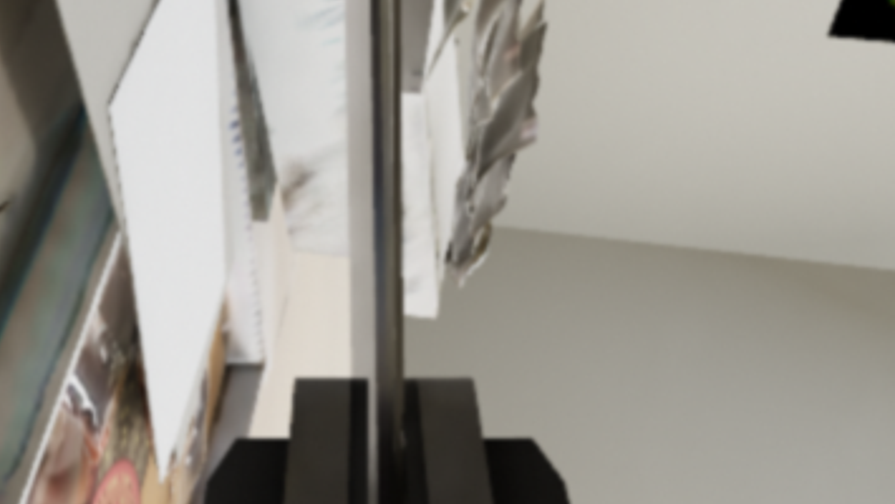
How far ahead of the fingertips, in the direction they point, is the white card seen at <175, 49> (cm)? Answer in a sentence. The forward distance from the fingertips along the gripper's axis to the white card seen at <175, 49> is 29.6 centimetres.
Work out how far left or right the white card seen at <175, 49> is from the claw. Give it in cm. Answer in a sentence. With respect to the gripper tips, the lateral displacement of the white card seen at <175, 49> is 6.6 centimetres left.
